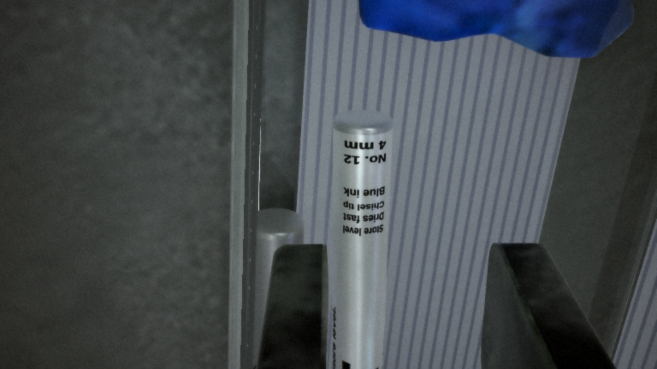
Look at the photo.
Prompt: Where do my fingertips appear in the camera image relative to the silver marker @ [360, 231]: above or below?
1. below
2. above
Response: 1.

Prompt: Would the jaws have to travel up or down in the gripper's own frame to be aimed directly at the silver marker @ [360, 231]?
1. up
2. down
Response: 2.

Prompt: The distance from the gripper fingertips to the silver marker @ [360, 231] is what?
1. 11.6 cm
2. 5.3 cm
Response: 2.

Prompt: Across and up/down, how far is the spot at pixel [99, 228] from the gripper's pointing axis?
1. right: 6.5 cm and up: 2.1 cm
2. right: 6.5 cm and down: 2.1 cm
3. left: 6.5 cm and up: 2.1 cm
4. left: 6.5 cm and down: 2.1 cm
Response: 4.

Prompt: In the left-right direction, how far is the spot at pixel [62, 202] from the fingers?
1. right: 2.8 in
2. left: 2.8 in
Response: 2.

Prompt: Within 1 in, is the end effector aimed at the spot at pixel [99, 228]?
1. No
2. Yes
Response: 1.

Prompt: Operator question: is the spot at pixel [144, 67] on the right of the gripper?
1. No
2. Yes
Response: 1.

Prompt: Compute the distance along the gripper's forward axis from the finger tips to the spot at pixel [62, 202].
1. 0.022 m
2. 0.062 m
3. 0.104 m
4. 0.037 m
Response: 2.

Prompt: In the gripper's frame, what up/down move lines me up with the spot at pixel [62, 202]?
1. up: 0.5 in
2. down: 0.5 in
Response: 2.

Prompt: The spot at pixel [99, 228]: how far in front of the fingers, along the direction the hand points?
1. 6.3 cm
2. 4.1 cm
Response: 1.

